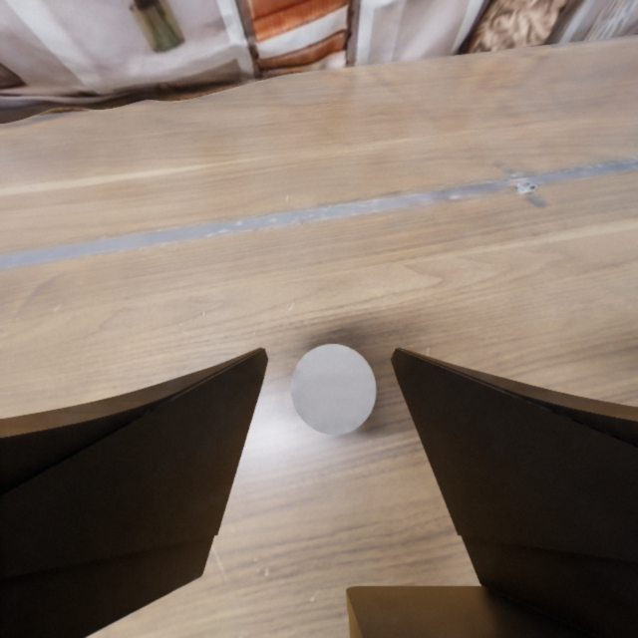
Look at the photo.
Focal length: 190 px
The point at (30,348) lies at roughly 17.0 centimeters from the camera.
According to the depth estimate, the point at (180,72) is 24.4 centimeters from the camera.
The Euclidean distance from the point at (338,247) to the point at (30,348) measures 30.1 centimeters.
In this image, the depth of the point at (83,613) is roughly 2.8 centimeters.
